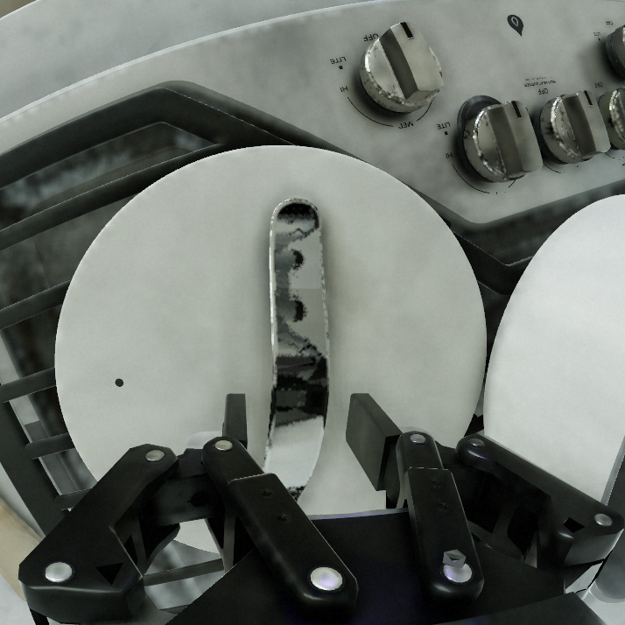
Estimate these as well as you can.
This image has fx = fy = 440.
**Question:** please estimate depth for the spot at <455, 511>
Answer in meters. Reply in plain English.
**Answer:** Close to 0.088 m.

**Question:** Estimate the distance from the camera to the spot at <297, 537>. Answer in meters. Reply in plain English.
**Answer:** It's 0.078 m away.

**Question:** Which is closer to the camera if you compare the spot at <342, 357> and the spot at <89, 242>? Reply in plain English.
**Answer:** the spot at <342, 357>

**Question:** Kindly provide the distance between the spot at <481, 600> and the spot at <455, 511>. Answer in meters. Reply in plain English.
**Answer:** Roughly 0.023 m in a straight line.

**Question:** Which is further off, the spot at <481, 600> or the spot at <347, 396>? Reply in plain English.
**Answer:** The spot at <347, 396> is deeper.

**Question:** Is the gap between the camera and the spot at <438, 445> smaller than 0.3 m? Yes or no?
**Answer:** yes

